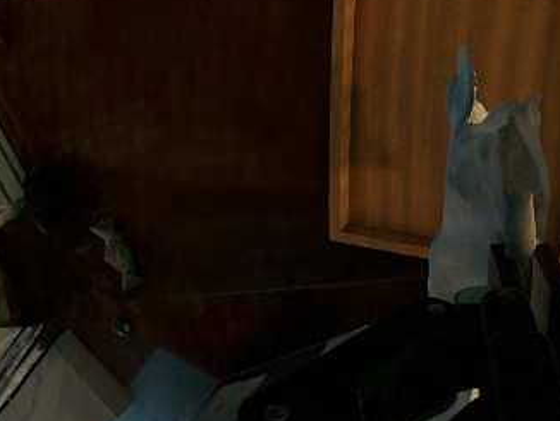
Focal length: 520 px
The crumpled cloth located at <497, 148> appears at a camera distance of 150 millimetres.
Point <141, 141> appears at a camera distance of 462 millimetres.
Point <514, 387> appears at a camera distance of 79 millimetres.
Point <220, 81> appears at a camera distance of 398 millimetres.
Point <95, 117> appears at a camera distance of 480 millimetres.
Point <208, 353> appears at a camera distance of 541 millimetres.
